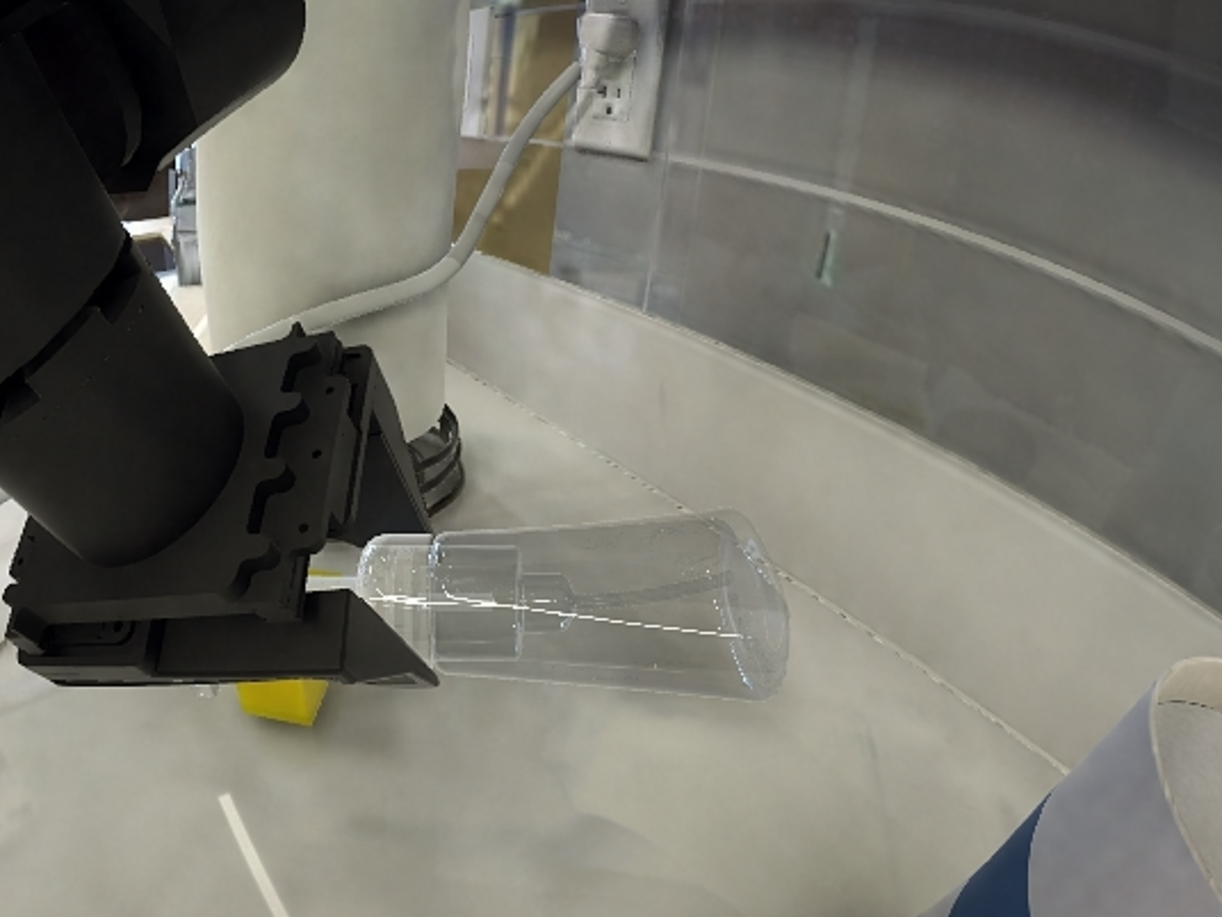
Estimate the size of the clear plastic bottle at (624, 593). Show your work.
Physical size: about 10.9 cm
Endpoints: (428, 577), (788, 608)
Apparent size = sqrt((788 - 428)^2 + (608 - 577)^2) = 361 px
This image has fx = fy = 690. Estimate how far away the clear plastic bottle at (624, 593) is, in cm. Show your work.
Depth = focal length * physical size / apparent size = 690 * 10.9 / 361 = 20.8 cm
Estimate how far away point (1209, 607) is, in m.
0.196
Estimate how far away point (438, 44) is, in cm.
27.0
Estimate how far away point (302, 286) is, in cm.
29.8
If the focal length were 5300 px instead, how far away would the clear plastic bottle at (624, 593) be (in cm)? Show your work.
Depth = focal length * physical size / apparent size = 5300 * 10.9 / 361 = 160.0 cm
